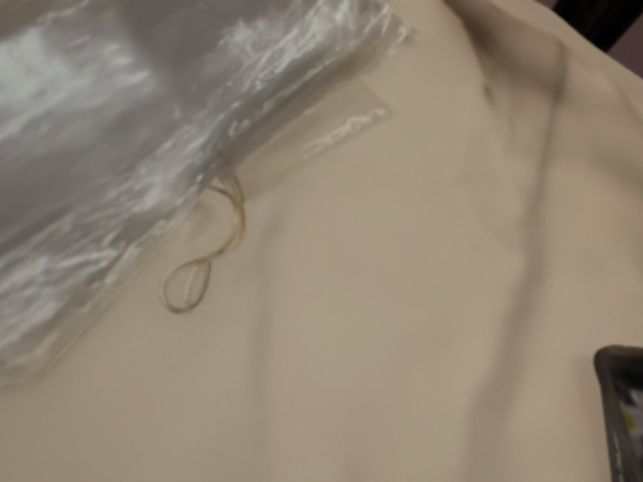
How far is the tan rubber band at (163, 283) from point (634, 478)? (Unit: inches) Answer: 6.0
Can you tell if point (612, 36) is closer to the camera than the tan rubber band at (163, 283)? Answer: No
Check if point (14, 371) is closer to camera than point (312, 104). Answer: Yes
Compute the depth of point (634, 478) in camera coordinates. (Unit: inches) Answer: 4.8
